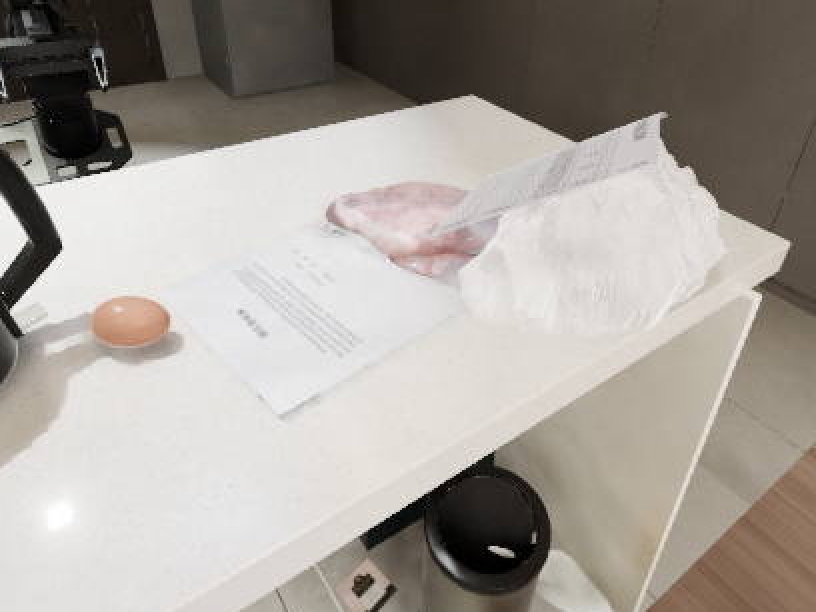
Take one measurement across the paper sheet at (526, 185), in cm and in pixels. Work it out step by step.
Actual size ≈ 20.7 cm
Opposite edges: (452, 213), (657, 138)
Apparent size = √((657 - 452)² + (213 - 138)²) = 218 px
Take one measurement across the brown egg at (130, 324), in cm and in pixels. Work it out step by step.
Actual size ≈ 4.2 cm
Opposite edges: (130, 296), (130, 348)
Apparent size = 348 - 296 = 52 px
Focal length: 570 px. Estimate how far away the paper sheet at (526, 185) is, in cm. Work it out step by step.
Distance = focal length · actual size / apparent size = 570 · 20.7 / 218 = 54.1 cm
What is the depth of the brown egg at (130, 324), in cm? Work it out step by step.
Distance = focal length · actual size / apparent size = 570 · 4.2 / 52 = 46.0 cm
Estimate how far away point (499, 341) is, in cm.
51.0
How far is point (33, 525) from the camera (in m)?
0.355
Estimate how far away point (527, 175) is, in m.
0.606
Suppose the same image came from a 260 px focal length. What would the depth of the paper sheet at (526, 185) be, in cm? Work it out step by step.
Distance = focal length · actual size / apparent size = 260 · 20.7 / 218 = 24.7 cm
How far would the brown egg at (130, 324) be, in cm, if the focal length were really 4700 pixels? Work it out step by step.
Distance = focal length · actual size / apparent size = 4700 · 4.2 / 52 = 379.6 cm
